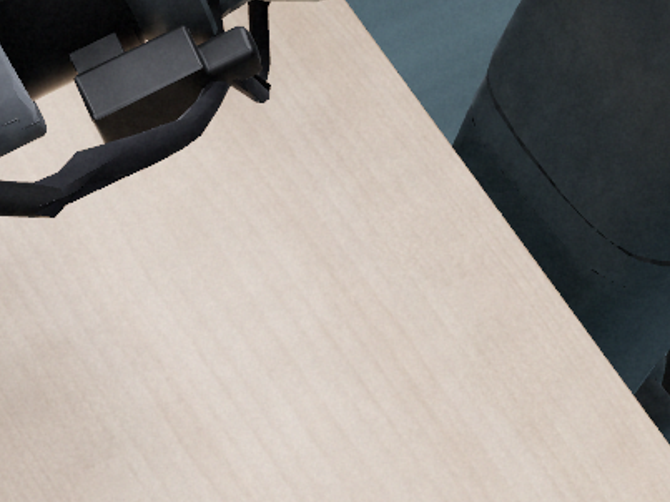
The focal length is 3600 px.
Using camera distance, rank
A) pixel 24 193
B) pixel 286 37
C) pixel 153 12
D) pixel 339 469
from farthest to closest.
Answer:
pixel 286 37 → pixel 339 469 → pixel 153 12 → pixel 24 193

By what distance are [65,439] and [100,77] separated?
0.853 feet

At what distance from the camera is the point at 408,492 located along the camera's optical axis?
0.879 m

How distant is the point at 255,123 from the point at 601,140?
110 millimetres

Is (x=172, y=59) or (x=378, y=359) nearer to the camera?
(x=172, y=59)

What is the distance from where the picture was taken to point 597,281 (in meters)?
1.010

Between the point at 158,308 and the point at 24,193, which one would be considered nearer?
the point at 24,193

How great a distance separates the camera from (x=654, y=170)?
97.6 cm

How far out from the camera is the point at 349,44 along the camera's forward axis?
94.2cm

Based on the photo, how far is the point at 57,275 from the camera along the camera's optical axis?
896 millimetres

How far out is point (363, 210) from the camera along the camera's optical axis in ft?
3.010

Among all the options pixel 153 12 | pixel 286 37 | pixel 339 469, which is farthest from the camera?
pixel 286 37

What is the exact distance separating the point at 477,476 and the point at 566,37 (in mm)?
155

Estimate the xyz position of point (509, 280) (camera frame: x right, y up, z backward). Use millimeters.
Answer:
(44, -7, -913)

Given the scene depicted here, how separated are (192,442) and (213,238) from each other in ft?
0.191

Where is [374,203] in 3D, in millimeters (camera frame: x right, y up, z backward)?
(10, 12, -919)

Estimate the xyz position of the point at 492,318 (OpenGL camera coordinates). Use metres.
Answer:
(0.040, -0.017, -0.907)

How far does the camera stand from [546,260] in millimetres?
1018

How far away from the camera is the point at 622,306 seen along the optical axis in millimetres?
1020

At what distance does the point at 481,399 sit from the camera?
0.895 metres

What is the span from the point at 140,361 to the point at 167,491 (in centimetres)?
3.6

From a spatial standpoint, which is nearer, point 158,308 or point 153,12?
point 153,12

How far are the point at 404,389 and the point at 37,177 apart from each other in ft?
0.353
